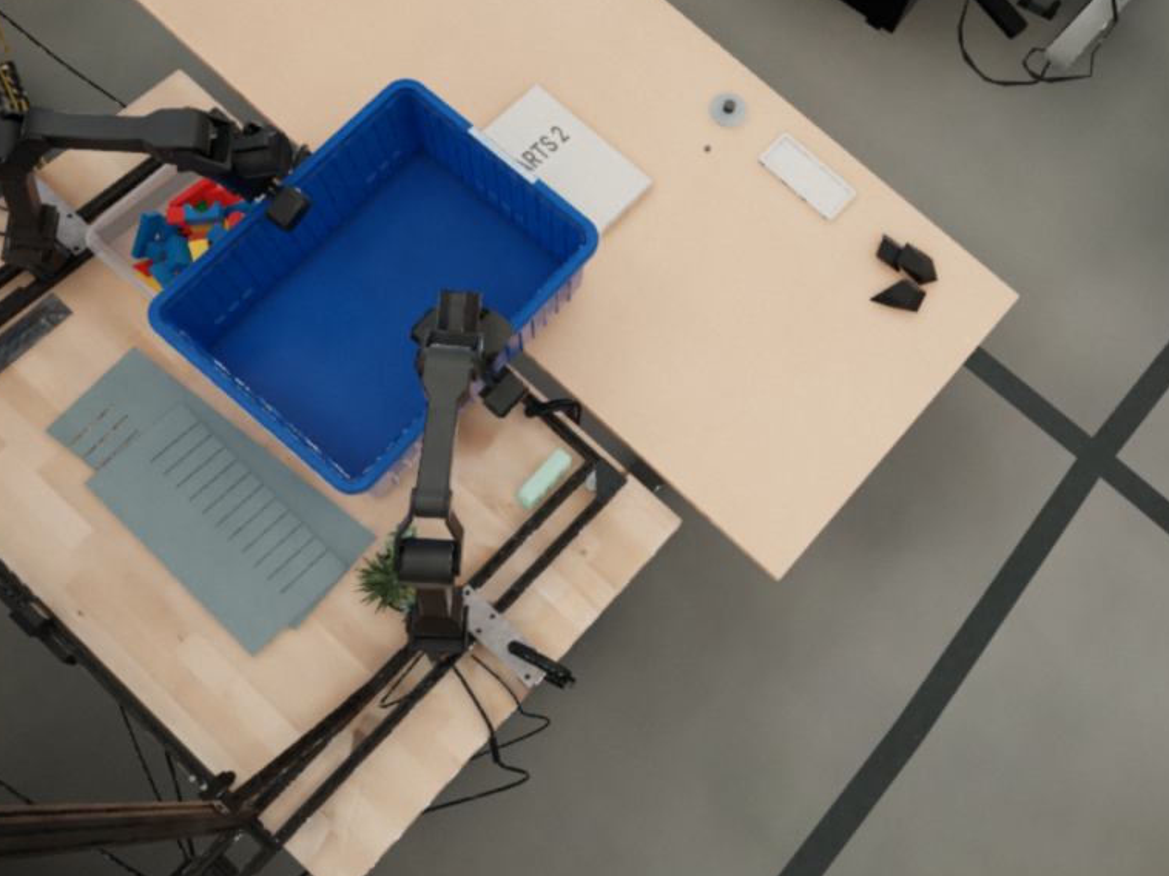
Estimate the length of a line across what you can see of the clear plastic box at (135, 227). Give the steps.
Actual size ≈ 18.8 cm
Edge pixels: (118, 272), (159, 168)
Size in the image = sqrt((159 - 118)^2 + (272 - 168)^2) = 112 px
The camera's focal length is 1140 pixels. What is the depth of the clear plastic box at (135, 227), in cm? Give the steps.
Depth = focal length * actual size / size in the image = 1140 * 18.8 / 112 = 191.4 cm
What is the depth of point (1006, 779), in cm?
263.8
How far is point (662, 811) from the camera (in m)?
2.504
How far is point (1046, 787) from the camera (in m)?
2.645
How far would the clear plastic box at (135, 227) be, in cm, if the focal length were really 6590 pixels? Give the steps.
Depth = focal length * actual size / size in the image = 6590 * 18.8 / 112 = 1106.2 cm
